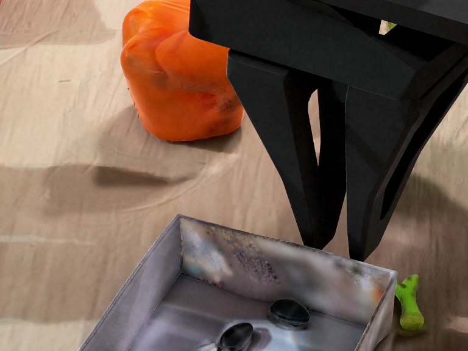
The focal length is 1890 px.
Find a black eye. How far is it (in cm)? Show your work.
Position in the image: (284, 314)
Edges: (271, 304), (309, 319)
Apparent span = √((309 − 271)² + (319 − 304)²) = 41 px
Physical span ≈ 1.3 cm
Depth = focal length × physical span / apparent span = 1890 × 1.3 / 41 = 59.9 cm
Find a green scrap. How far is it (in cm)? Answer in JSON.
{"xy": [412, 319], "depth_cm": 57.0}
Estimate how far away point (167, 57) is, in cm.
61.8
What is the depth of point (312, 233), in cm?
56.4
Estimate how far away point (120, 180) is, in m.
0.63
